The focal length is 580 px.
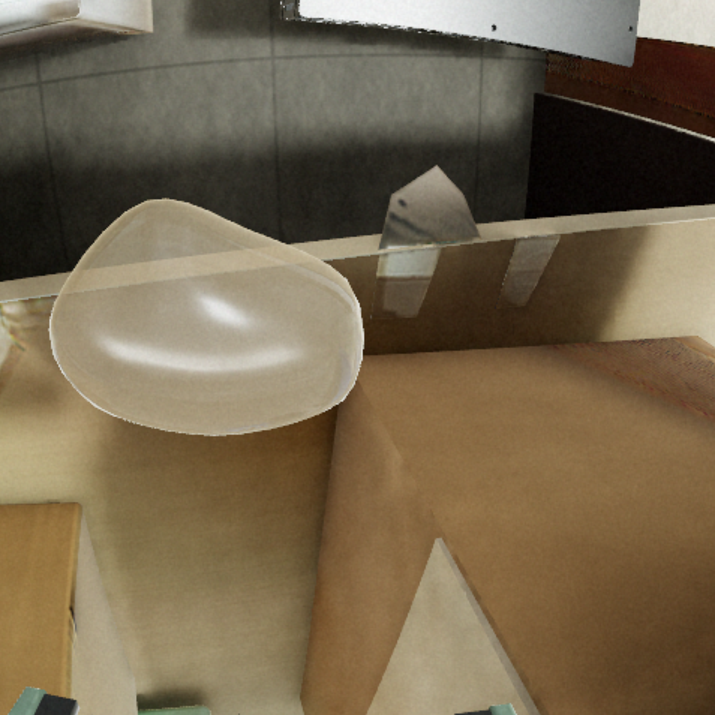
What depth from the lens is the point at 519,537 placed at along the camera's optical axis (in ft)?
0.64

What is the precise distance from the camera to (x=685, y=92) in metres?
0.76

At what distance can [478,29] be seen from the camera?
0.67m

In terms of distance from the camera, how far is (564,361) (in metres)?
0.32

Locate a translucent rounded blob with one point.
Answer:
(251, 302)

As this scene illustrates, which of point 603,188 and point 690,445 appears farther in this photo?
point 603,188

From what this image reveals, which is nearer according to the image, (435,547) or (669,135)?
(435,547)

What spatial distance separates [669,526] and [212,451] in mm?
226

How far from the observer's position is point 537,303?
1.048 ft

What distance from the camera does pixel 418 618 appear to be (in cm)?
20.8

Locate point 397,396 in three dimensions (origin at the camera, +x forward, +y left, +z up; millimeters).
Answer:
(269, -19, -18)

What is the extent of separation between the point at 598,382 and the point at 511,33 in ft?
1.94

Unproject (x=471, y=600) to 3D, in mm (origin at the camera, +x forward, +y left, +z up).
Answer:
(172, -37, -77)

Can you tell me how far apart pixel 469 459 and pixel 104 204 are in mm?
959

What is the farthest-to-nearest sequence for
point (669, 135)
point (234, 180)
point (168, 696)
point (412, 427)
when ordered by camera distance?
point (234, 180) > point (669, 135) > point (168, 696) > point (412, 427)

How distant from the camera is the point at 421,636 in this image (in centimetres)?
20.5

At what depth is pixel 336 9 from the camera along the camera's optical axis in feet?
1.99

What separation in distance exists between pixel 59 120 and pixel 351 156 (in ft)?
1.83
